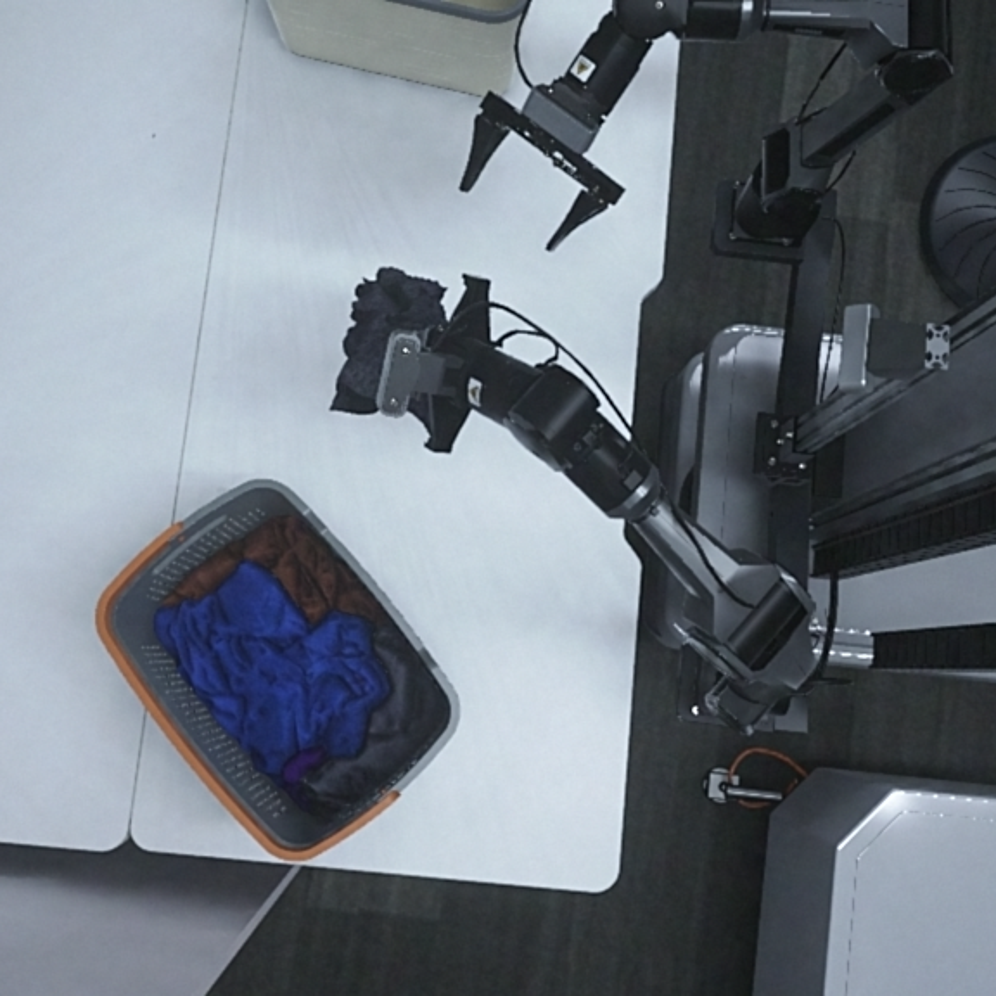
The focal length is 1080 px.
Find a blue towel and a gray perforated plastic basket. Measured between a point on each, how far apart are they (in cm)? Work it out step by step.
Blue towel: at (306, 676), depth ≈ 130.7 cm
Gray perforated plastic basket: at (232, 782), depth ≈ 117.4 cm
Gap across the image ≈ 10.9 cm
Depth gap = 130.7 − 117.4 = 13.3 cm
Total distance = √(gap across the image² + depth gap²) = √(10.9² + 13.3²) = 17.2 cm
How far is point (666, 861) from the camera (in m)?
2.047
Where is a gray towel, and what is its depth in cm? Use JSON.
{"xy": [331, 792], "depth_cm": 128.9}
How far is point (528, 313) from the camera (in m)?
1.431
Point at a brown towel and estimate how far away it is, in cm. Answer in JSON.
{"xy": [306, 561], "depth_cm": 132.0}
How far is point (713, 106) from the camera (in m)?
2.291
